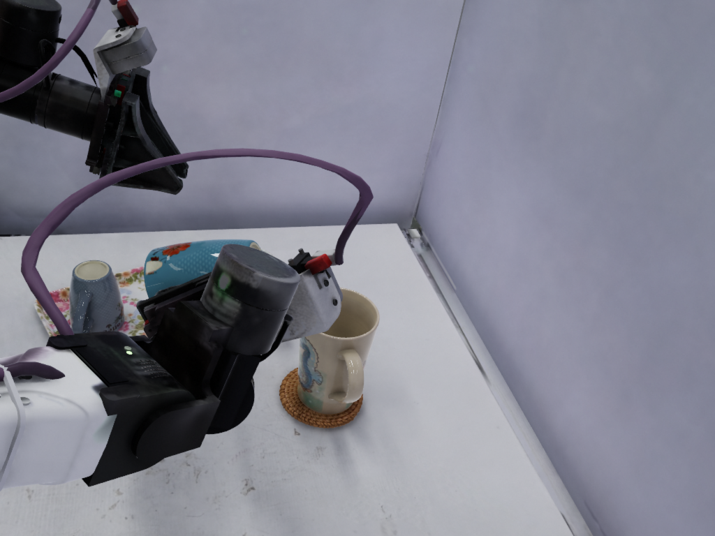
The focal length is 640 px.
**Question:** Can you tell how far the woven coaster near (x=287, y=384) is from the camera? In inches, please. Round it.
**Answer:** The woven coaster near (x=287, y=384) has a depth from the camera of 33 inches.

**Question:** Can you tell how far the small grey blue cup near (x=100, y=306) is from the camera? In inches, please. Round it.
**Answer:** The small grey blue cup near (x=100, y=306) has a depth from the camera of 33 inches.

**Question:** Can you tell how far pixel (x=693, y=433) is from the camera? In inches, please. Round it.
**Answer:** Pixel (x=693, y=433) has a depth from the camera of 24 inches.

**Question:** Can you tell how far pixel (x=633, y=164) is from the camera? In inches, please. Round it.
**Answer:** Pixel (x=633, y=164) has a depth from the camera of 26 inches.

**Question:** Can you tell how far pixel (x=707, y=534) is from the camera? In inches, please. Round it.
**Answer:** Pixel (x=707, y=534) has a depth from the camera of 23 inches.

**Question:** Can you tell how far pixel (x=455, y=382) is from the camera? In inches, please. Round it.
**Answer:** Pixel (x=455, y=382) has a depth from the camera of 35 inches.

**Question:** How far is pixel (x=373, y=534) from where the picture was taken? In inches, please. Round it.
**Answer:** The range from the camera to pixel (x=373, y=534) is 27 inches.

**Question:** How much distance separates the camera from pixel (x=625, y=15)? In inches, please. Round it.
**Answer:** The range from the camera to pixel (x=625, y=15) is 26 inches.

